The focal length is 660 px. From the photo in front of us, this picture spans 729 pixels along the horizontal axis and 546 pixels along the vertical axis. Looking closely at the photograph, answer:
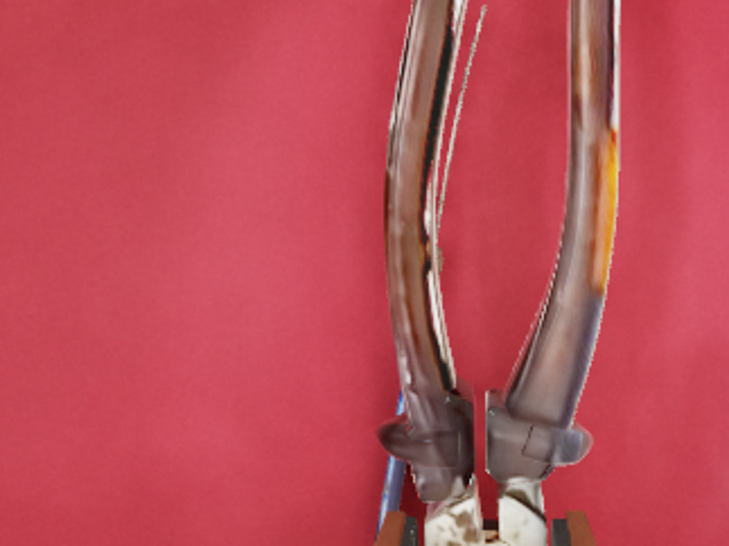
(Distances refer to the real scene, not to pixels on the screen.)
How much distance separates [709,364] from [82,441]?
0.17 metres

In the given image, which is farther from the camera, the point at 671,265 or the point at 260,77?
the point at 671,265

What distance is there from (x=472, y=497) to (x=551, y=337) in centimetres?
3.8

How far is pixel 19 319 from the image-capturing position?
0.15m

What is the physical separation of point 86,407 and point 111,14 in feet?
0.28

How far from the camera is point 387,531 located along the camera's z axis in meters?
0.14

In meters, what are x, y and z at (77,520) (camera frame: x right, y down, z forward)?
(-0.060, 0.053, 0.162)

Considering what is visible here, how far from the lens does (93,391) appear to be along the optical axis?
0.16 m

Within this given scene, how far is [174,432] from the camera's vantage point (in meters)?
0.16

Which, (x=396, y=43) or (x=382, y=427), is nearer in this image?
(x=382, y=427)

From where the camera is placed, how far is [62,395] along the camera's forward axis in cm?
15.8

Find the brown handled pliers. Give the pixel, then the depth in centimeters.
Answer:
(425,368), 13.4 centimeters

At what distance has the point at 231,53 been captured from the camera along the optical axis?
158 mm

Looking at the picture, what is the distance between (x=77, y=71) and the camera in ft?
0.50

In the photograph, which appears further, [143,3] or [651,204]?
[651,204]

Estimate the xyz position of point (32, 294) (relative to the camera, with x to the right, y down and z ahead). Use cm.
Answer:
(-6.7, 0.4, 15.5)

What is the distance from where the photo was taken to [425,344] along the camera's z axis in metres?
0.13

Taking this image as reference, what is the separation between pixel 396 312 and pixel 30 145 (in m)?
0.09
